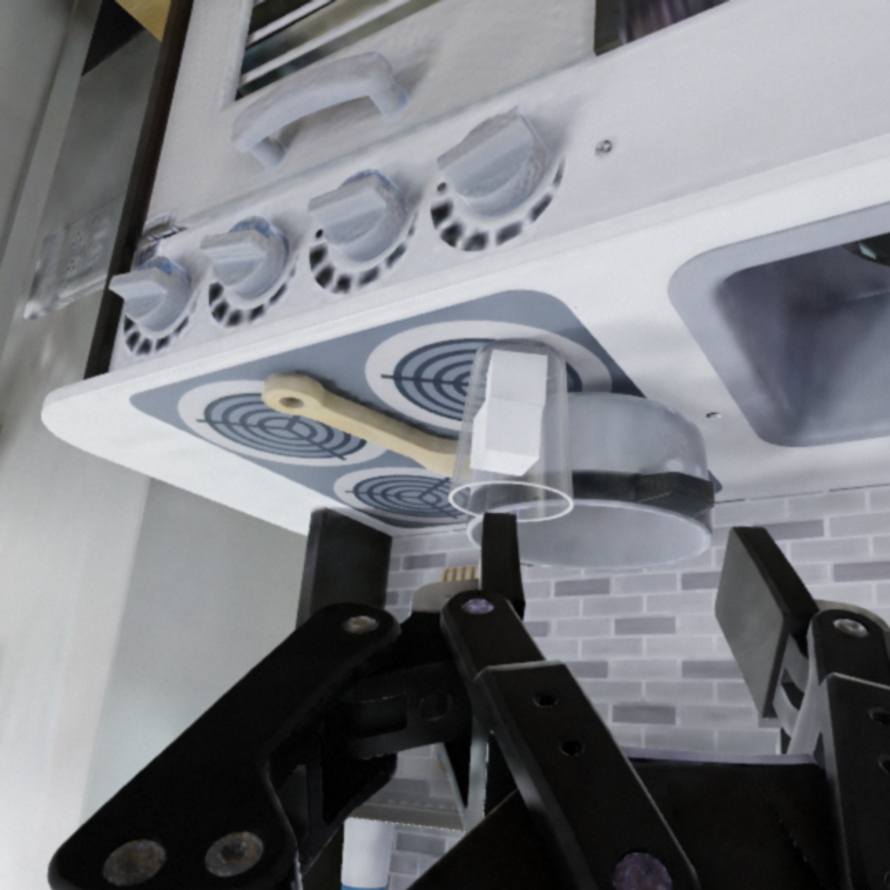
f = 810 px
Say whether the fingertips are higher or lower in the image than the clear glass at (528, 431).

lower

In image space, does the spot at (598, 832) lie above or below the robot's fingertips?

below

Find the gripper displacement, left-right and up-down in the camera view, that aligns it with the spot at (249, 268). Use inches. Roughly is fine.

6 inches to the left, 1 inch up

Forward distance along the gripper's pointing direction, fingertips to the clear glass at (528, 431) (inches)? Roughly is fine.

6 inches

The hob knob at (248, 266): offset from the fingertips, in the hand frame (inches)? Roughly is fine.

6 inches to the left, 1 inch up, 10 inches forward

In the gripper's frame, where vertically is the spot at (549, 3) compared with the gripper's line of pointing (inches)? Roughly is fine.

6 inches up

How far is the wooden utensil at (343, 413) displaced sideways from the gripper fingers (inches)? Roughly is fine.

4 inches to the left

